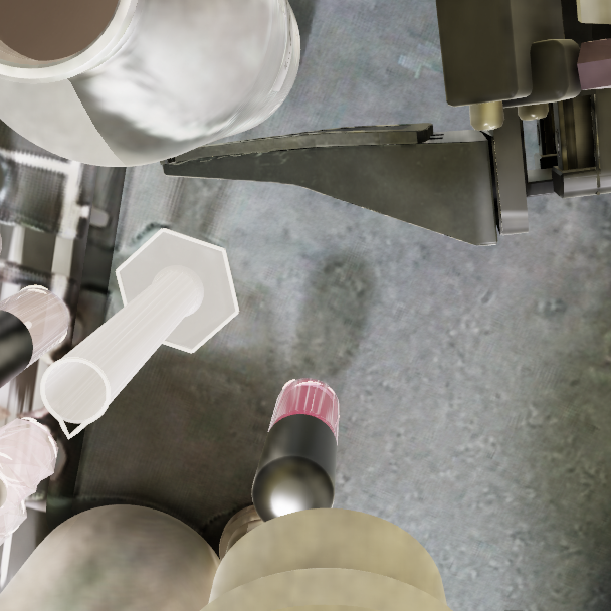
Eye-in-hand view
range to the clear measuring cylinder at (181,301) - 12 inches
the surface at (357,456) depth (from camera) - 14 inches
the surface at (196,64) z-depth - 6 inches
